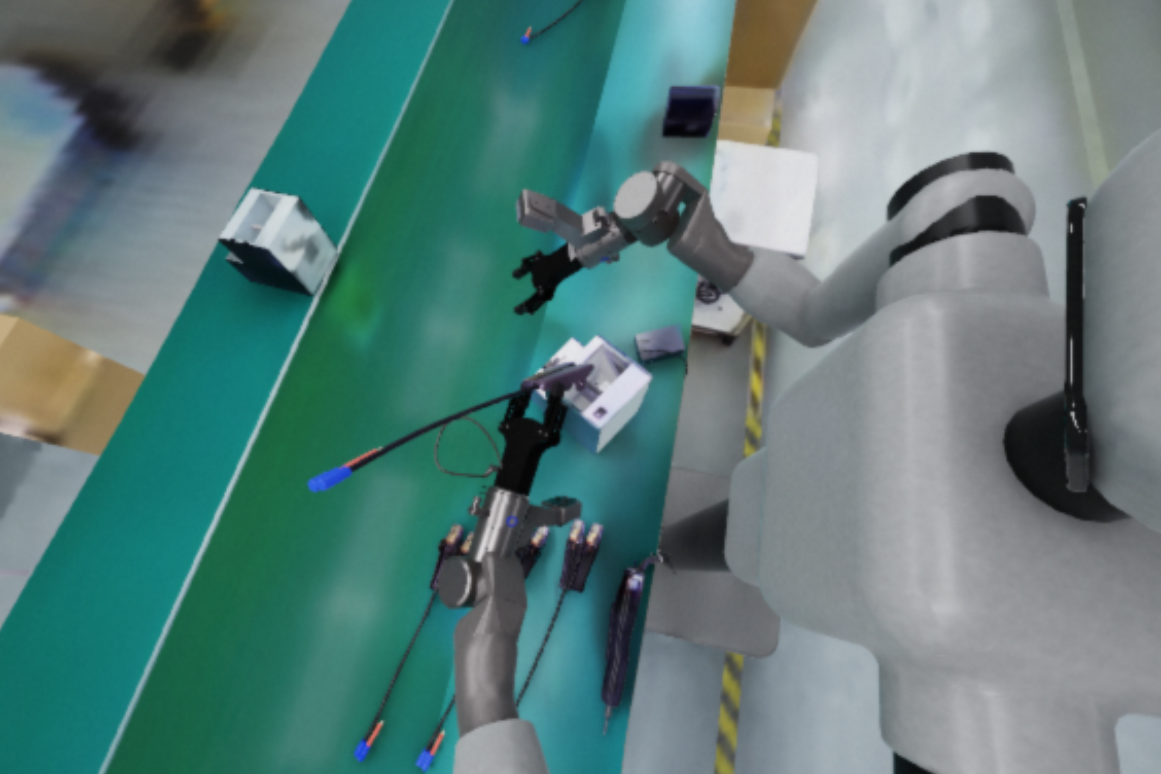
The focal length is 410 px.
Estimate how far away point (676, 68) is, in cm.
105.6
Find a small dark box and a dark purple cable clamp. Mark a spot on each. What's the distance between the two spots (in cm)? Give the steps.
Small dark box: pixel (686, 120), depth ≈ 94.6 cm
Dark purple cable clamp: pixel (573, 371), depth ≈ 54.9 cm
Offset across the image ≈ 71.3 cm
Depth offset = 94.6 - 54.9 = 39.7 cm
Straight-line distance = sqrt(offset across the image^2 + depth offset^2) = sqrt(71.3^2 + 39.7^2) = 81.6 cm
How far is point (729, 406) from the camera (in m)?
1.55
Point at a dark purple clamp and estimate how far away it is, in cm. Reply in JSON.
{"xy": [581, 544], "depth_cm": 68.4}
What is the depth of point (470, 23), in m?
1.19
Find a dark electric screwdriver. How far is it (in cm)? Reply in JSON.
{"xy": [616, 670], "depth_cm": 62.5}
